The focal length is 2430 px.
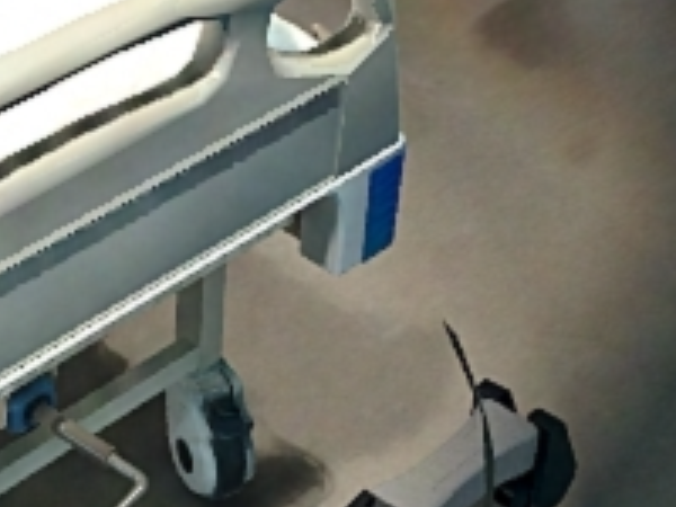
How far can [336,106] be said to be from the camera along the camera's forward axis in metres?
2.349

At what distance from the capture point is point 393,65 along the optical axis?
2388 millimetres

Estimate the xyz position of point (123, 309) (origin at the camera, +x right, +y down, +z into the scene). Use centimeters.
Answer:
(-19.4, 5.1, 222.6)

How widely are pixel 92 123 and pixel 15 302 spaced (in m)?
0.167

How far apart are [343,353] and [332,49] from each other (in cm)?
76.7

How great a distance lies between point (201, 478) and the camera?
2747mm

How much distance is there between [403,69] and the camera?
11.610 ft

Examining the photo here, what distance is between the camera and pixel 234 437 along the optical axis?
2.740 metres

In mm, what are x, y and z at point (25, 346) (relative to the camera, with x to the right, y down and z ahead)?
(-271, 82, 2147)

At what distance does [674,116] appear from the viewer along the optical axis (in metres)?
3.496

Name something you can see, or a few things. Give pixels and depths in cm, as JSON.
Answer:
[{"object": "hospital bed", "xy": [79, 248], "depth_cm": 214.0}]

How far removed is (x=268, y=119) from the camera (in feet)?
7.423

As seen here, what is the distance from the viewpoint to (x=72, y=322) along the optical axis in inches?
85.99
